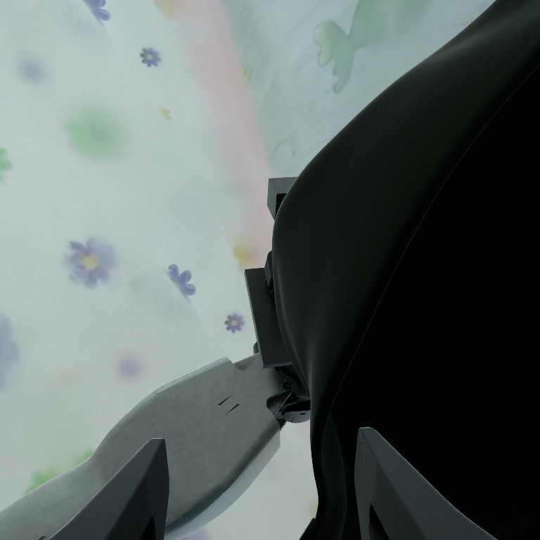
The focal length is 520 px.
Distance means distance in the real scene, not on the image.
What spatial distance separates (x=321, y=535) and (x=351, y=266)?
0.082m

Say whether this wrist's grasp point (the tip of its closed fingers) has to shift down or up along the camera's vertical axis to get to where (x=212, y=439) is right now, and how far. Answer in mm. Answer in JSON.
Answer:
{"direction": "down", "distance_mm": 81}

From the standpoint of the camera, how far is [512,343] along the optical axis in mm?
233

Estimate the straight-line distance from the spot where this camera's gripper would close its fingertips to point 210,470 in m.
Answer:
0.269

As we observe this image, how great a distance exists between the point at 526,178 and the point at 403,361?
96mm

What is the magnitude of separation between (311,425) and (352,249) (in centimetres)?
4.4

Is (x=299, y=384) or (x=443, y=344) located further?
(x=299, y=384)

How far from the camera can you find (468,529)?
0.068 metres

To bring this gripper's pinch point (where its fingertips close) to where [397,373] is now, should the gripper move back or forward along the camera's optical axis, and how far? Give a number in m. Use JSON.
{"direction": "forward", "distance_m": 0.126}

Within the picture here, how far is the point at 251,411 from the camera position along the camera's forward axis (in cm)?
37.4

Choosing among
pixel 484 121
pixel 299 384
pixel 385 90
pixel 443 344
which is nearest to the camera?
pixel 484 121

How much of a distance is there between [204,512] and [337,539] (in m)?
0.231

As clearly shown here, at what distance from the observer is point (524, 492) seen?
0.661ft

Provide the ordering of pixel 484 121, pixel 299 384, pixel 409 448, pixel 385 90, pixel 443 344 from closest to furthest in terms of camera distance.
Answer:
1. pixel 484 121
2. pixel 385 90
3. pixel 409 448
4. pixel 443 344
5. pixel 299 384

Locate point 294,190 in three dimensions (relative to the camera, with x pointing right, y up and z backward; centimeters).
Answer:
(0.8, 2.4, -15.9)

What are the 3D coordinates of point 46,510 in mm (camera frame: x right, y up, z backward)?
(-150, -162, -348)

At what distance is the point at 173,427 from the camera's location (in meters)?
0.371

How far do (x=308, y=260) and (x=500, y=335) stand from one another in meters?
0.139

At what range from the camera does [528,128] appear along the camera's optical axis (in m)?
0.207

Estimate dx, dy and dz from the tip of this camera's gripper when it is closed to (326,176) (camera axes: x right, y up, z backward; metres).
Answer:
(0.017, 0.064, -0.031)

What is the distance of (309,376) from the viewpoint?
138 millimetres

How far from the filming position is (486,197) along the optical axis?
230mm

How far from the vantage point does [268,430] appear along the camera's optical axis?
36.9 centimetres

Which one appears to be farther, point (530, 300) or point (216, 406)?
point (216, 406)

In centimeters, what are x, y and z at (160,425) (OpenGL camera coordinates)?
(-7.9, -11.1, -37.2)

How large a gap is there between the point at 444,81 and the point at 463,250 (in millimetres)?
148

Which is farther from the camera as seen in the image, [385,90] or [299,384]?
[299,384]
